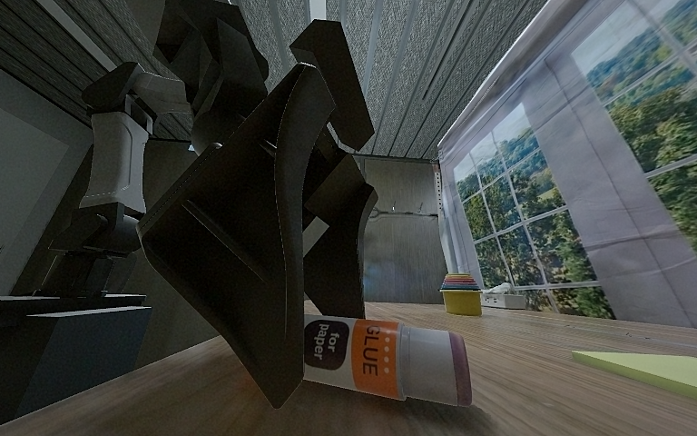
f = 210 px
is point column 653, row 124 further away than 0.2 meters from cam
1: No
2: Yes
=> 2
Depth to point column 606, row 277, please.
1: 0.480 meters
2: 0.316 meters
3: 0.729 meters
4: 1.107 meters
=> 1
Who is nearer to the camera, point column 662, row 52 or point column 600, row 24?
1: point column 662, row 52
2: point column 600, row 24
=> 1
